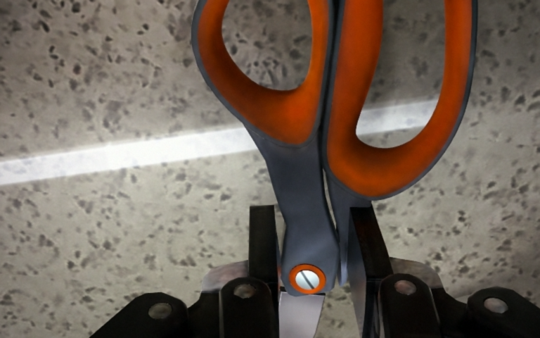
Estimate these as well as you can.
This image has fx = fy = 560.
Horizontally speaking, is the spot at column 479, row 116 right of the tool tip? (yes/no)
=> Yes.
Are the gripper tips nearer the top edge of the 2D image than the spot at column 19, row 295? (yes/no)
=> Yes.
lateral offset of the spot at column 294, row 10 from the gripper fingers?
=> Left by 0.5 centimetres.
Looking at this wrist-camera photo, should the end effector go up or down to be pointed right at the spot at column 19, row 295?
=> Down.
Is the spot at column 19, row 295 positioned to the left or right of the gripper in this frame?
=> Left.
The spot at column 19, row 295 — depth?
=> About 23.4 centimetres.
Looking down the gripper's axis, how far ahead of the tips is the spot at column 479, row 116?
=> About 4.5 centimetres.
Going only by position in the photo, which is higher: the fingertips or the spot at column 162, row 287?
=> The fingertips.
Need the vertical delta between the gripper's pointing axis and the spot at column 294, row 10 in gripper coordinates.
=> Up by 5.8 centimetres.
